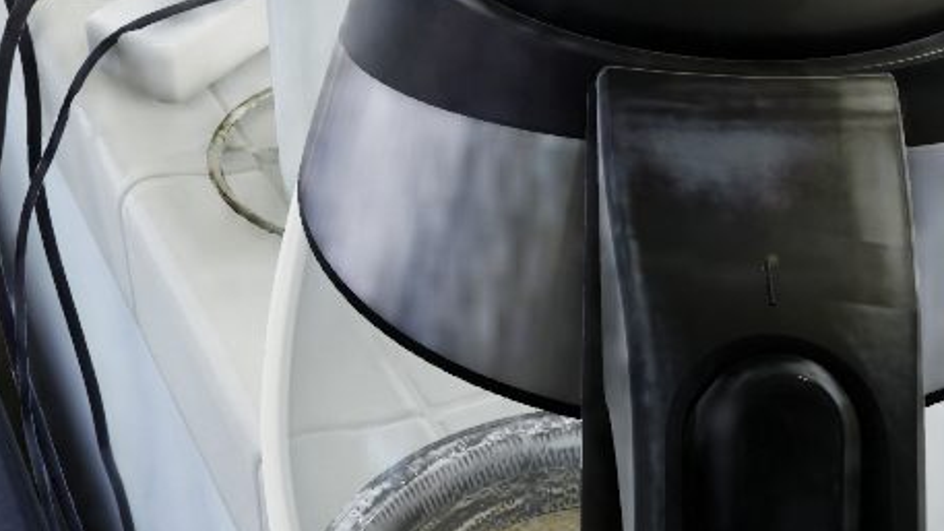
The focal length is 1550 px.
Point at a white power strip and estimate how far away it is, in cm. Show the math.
Location: (211, 40)
Opposite edges: (175, 16), (200, 88)
Size in pixels = √((200 - 175)² + (88 - 16)²) = 76 px
Actual size ≈ 2.9 cm
Distance = focal length × actual size / size in pixels = 1550 × 2.9 / 76 = 59.1 cm
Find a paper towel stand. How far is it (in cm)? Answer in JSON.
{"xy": [211, 158], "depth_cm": 58.0}
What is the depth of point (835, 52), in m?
0.21
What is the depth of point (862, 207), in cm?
19.3
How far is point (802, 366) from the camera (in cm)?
17.6
